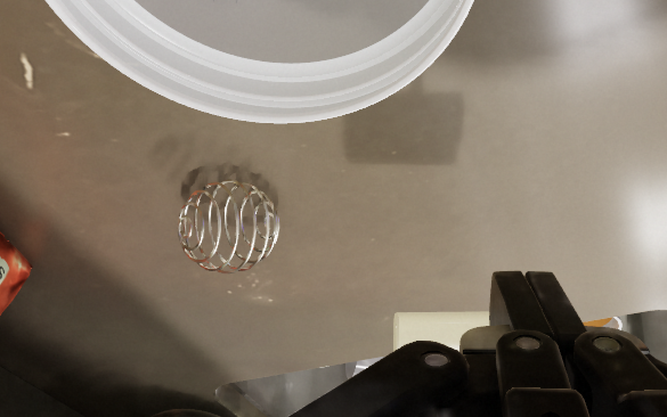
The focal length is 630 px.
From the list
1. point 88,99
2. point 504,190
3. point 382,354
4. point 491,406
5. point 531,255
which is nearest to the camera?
point 491,406

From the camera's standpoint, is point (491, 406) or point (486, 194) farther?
point (486, 194)

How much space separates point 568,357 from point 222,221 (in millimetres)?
285

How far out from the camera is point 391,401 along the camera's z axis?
0.103m

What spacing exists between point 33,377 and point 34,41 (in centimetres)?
35.6

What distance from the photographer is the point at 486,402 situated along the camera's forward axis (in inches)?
4.45

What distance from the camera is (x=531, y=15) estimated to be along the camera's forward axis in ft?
0.870

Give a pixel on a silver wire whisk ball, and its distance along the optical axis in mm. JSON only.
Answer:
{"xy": [241, 218], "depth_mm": 372}

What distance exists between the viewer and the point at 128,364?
1.740ft

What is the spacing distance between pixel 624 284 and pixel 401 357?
1.135 feet

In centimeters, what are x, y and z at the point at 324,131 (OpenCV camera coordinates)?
(-0.4, -4.0, 32.6)

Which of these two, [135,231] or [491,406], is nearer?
[491,406]

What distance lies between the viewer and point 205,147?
13.40 inches

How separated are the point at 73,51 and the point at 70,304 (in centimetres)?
22.7

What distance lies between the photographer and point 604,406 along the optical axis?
0.106 metres

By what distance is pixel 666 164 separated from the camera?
325 mm

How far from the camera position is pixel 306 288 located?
435 millimetres

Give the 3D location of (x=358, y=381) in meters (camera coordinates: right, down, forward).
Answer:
(0.005, 0.029, 0.109)
